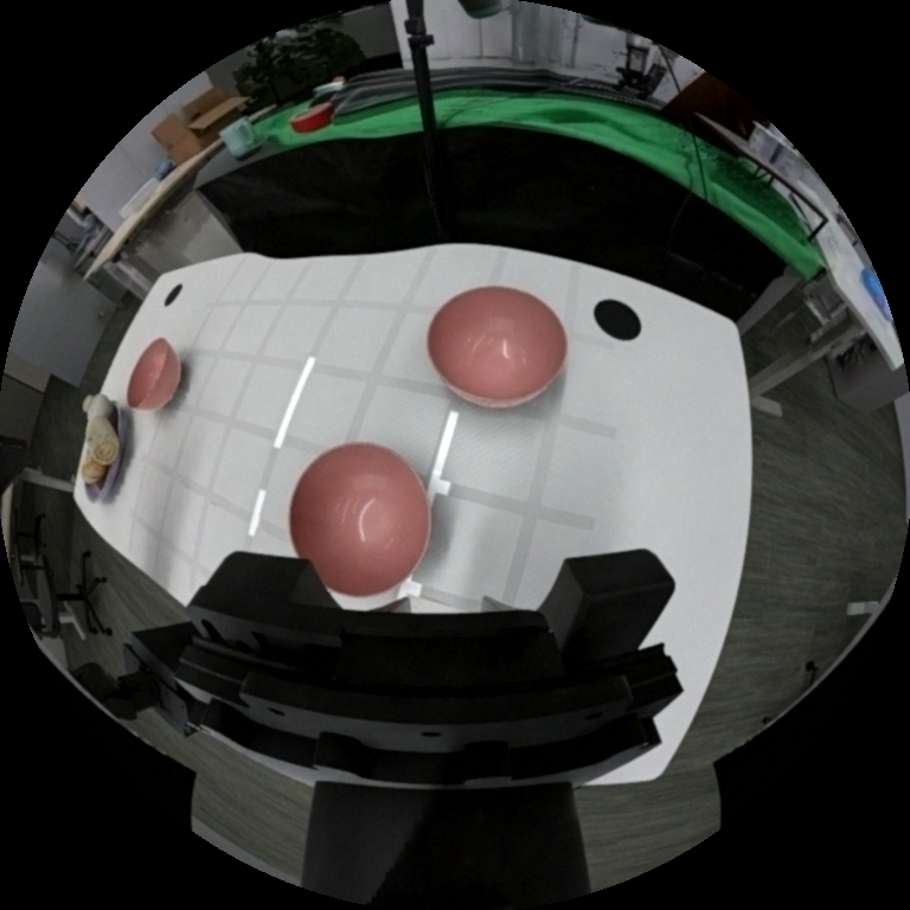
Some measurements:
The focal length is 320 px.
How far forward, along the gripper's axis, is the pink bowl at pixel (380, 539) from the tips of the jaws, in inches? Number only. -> 4.3
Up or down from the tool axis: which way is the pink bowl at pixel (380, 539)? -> down
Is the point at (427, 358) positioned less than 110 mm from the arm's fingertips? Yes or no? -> no
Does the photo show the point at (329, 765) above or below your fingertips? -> below
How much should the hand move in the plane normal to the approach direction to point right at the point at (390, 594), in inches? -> 2.0 to the left, 3.4 down
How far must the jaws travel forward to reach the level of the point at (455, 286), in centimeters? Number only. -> 27.4
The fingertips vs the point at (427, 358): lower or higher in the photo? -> lower
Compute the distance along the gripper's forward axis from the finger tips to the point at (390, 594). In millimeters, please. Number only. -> 81
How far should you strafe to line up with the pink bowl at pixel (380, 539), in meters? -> 0.058 to the left
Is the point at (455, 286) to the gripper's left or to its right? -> right
